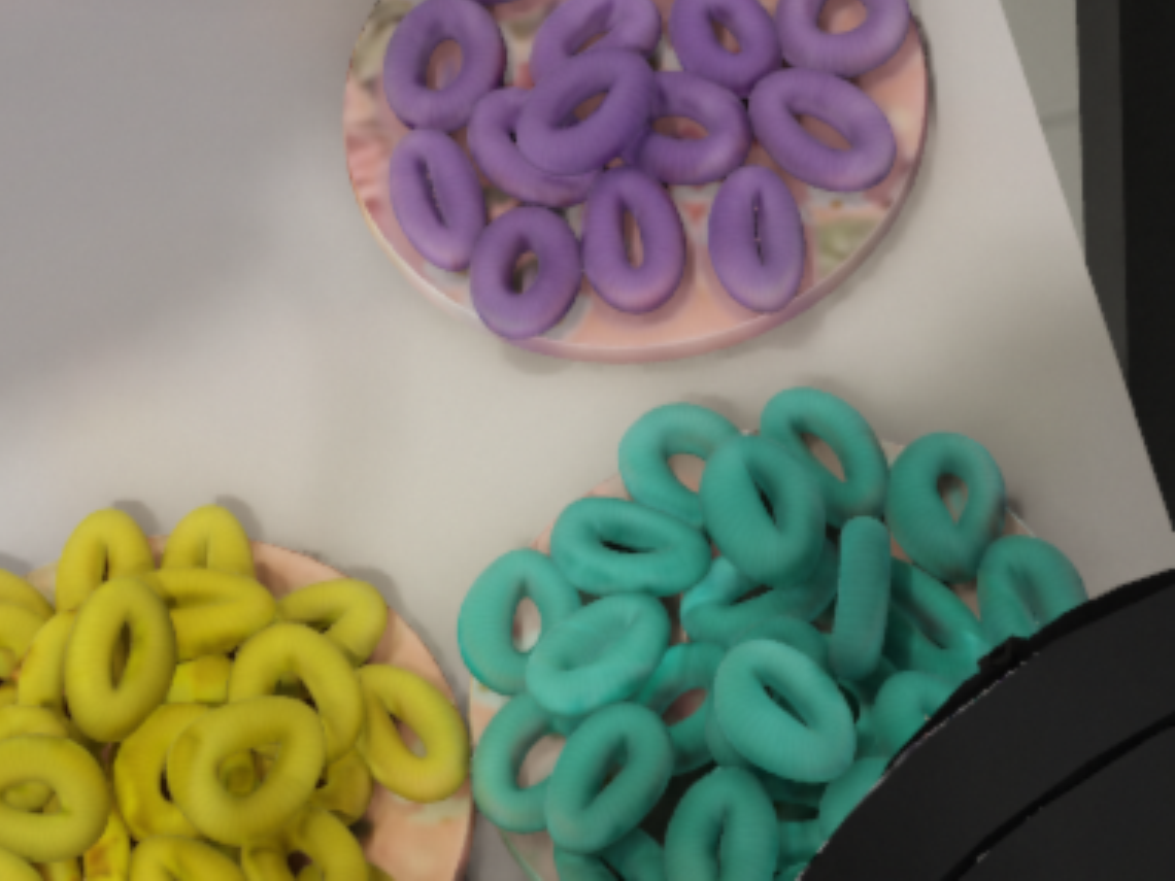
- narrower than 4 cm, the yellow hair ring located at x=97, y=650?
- Yes.
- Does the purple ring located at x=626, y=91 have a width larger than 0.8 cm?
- Yes.
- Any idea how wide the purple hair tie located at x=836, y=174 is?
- 2.0 cm.
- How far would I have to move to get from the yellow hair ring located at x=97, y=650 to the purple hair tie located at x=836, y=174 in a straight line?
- 15.5 cm.
